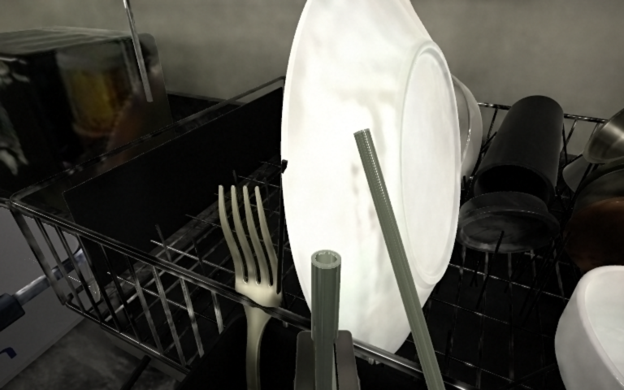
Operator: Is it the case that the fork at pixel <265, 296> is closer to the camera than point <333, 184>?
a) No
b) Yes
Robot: a
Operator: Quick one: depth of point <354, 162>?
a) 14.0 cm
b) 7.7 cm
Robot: a
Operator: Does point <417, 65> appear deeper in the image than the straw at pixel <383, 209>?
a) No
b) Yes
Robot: b
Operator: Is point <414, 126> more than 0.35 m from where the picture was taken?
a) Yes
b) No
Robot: b
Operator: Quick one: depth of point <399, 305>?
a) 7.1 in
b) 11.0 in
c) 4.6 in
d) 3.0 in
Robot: a
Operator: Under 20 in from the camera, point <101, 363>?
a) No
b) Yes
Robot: b
